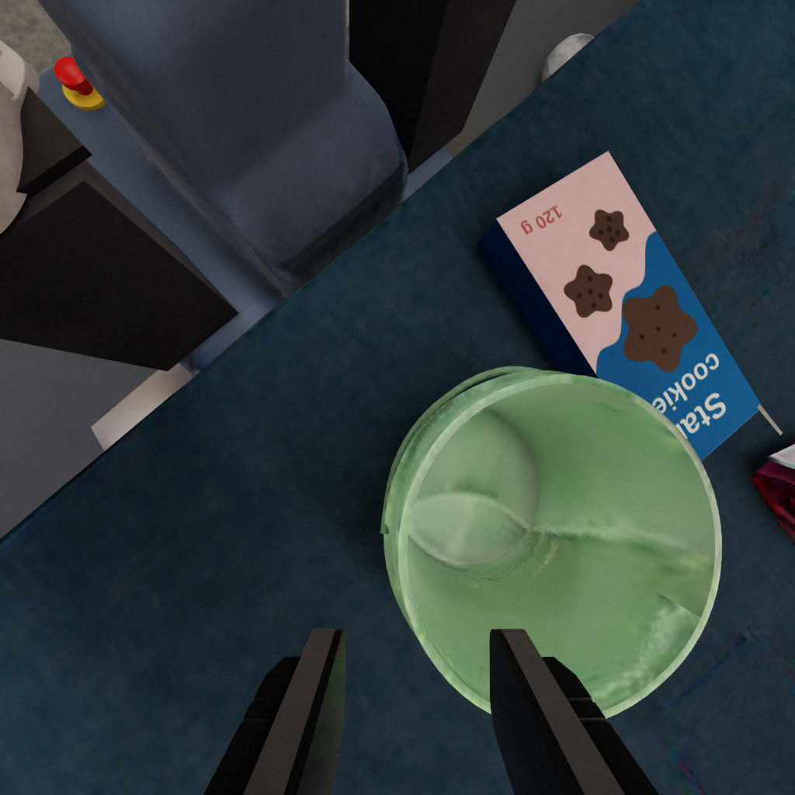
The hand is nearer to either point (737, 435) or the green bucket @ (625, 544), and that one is the green bucket @ (625, 544).
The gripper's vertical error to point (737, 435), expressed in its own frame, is 3.6 cm up.
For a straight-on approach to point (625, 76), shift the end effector 18.2 cm right and 32.9 cm up.
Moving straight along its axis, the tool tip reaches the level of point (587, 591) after 12.8 cm.
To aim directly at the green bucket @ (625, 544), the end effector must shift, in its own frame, down.
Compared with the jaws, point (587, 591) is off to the right.
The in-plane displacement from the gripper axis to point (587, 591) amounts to 10.3 cm right and 4.6 cm down.
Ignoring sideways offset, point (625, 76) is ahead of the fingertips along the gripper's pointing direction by 20.4 cm.
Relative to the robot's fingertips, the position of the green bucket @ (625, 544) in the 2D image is higher.
